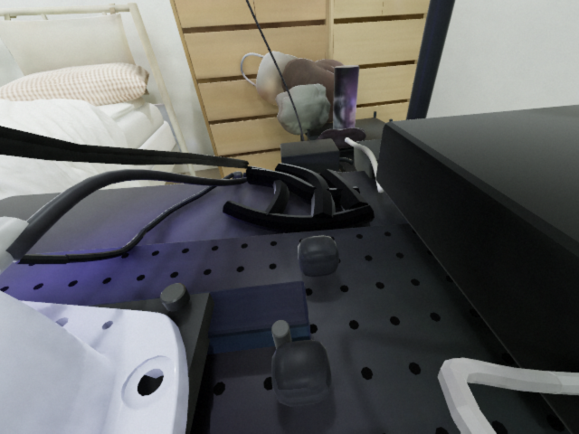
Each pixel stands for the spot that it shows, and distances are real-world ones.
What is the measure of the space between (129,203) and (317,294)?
0.876 ft

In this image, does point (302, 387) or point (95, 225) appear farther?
point (95, 225)

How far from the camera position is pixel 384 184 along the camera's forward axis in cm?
22.6

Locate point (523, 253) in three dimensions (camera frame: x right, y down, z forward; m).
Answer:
(0.099, 0.015, 0.093)

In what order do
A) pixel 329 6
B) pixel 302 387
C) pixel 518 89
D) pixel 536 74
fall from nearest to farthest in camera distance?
pixel 302 387 < pixel 536 74 < pixel 518 89 < pixel 329 6

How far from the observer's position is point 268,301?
0.13 m

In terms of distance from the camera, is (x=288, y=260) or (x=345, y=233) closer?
(x=288, y=260)

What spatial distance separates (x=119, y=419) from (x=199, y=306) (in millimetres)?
48

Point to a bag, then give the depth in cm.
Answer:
(271,87), 137.6 cm

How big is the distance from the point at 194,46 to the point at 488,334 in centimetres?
166.2

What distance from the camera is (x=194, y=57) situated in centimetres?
132.9

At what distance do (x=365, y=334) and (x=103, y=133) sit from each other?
1201mm

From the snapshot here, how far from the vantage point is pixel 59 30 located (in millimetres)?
1309

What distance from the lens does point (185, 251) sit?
203mm

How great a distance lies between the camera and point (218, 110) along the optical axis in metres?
1.50

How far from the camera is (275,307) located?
0.13 metres

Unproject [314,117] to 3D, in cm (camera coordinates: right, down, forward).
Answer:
(15.5, -57.8, 135.5)

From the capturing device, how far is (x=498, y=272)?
10.6 cm
